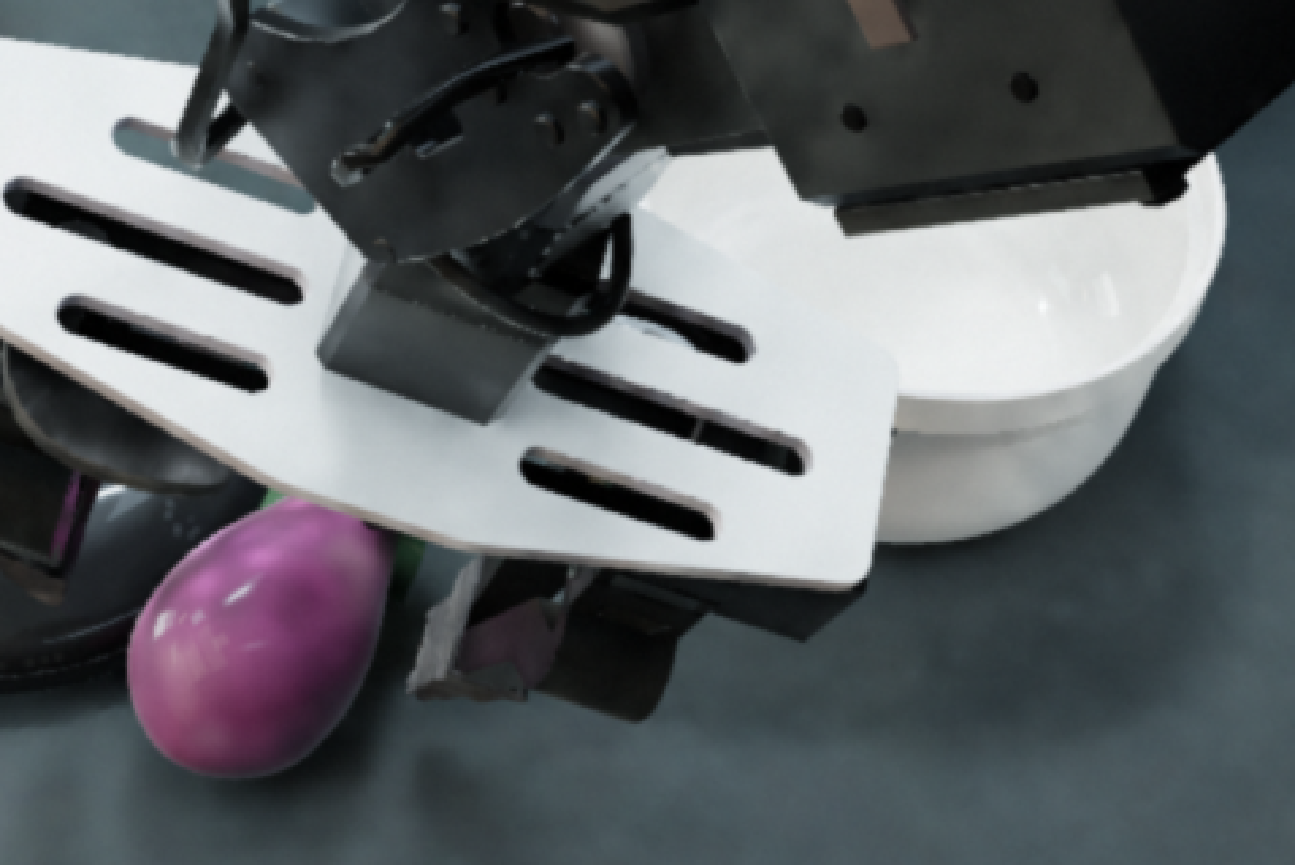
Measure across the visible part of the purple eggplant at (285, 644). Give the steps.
Physical span ≈ 4.0 cm
Edge pixels: (160, 583), (362, 682)
Span in the image = √((362 - 160)² + (682 - 583)²) = 225 px
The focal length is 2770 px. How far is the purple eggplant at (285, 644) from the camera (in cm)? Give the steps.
Depth = focal length × physical span / span in the image = 2770 × 4.0 / 225 = 49.2 cm
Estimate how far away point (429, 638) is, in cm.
49.6
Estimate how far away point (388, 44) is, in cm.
30.6
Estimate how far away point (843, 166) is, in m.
0.232
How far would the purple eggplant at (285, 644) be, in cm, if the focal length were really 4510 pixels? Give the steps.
Depth = focal length × physical span / span in the image = 4510 × 4.0 / 225 = 80.2 cm
